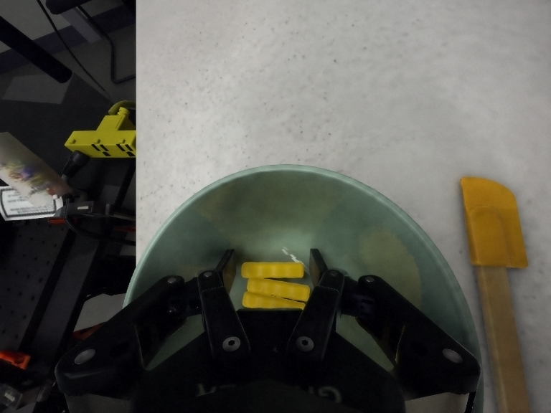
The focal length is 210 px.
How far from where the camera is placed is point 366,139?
0.207 meters

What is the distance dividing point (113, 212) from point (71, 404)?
29.9 centimetres

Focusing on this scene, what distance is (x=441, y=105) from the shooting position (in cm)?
20.1

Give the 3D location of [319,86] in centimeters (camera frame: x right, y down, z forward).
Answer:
(4.8, -13.0, 23.2)

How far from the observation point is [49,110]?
1.397ft

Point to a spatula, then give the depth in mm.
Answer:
(501, 246), 157 mm

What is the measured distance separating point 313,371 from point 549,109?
286 mm

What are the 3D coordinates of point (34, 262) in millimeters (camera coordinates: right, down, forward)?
(-362, 83, 320)

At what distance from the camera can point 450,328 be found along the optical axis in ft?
0.307

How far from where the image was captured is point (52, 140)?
0.402 m

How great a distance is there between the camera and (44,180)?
28.0cm

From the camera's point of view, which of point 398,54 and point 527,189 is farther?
point 398,54

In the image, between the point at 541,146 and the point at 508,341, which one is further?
the point at 541,146

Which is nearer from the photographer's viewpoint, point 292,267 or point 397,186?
point 292,267

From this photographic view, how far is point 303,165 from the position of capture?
11.6cm

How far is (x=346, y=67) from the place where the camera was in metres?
0.232

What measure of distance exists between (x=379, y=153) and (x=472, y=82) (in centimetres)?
11.0

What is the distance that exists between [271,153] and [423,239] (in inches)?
6.30
